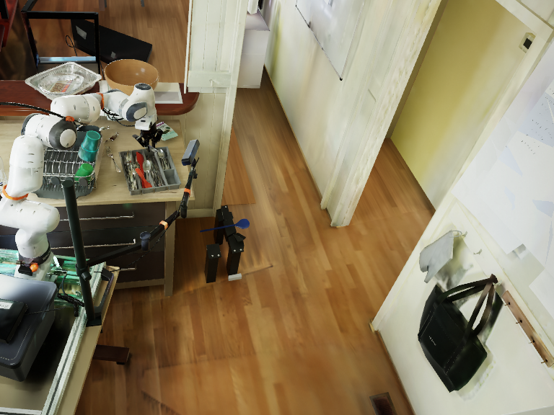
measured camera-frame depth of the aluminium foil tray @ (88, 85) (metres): 2.6
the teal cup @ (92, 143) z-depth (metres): 2.4
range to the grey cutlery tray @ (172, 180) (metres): 2.5
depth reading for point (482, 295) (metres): 2.1
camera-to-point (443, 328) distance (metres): 2.4
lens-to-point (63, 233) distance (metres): 2.5
